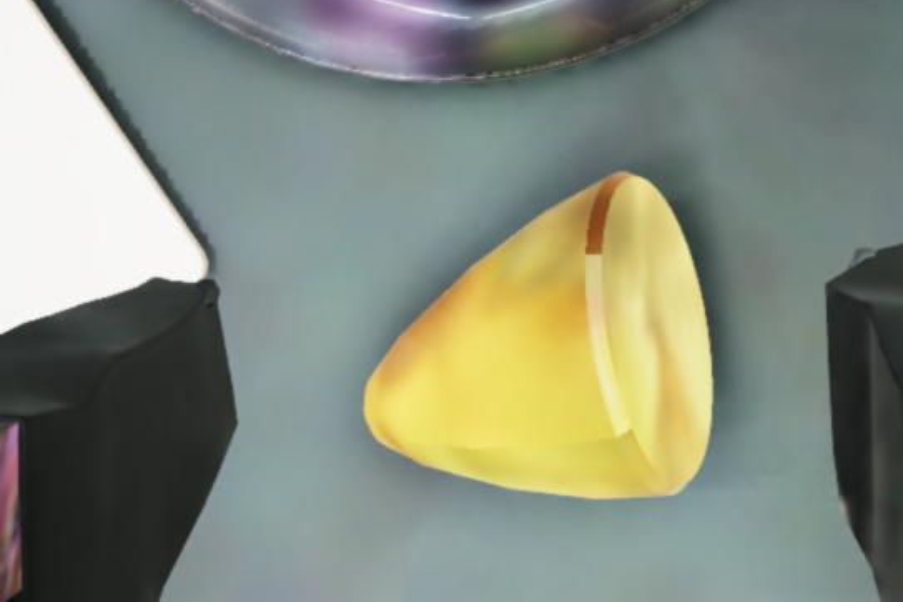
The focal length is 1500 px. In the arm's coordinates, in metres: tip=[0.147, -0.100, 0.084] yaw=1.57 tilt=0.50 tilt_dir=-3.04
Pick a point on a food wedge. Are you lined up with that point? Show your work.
Food wedge: pixel (611, 275)
Where the gripper would land: (591, 261)
Offset right in the picture ≈ 0.002 m
Offset up in the picture ≈ -0.001 m
Picture right, in the arm's axes = (cos(yaw), sin(yaw)) = (cos(1.57), sin(1.57)) = (0.001, 1.000)
Picture up, in the arm's axes = (-sin(yaw), cos(yaw)) = (-1.000, 0.001)
Move = offset right × picture right + offset up × picture up = 0.002 × (0.001, 1.000) + (-0.001) × (-1.000, 0.001) = (0.001, 0.002) m
New position = tip + move = (0.147, -0.100) + (0.001, 0.002) = (0.148, -0.098) m
Length of the move = √(0.001² + 0.002²) = 0.002 m
Lined up (within 0.02 m)? 0.002 < 0.02, so yes
